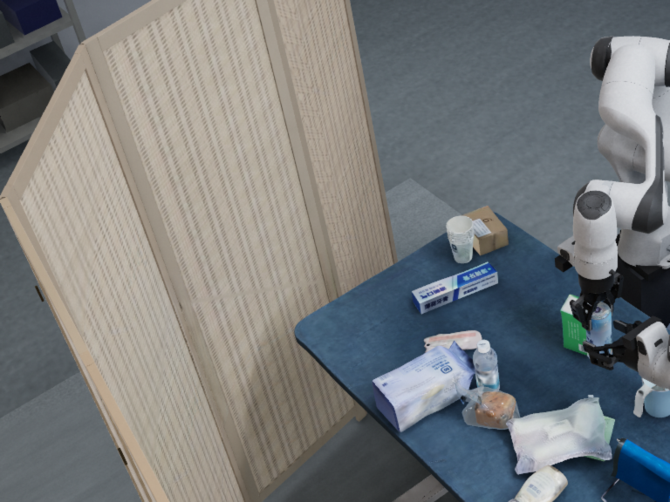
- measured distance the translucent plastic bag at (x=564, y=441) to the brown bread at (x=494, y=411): 0.18 m
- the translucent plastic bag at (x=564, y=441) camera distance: 2.61 m
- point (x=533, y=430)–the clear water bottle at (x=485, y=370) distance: 0.19 m
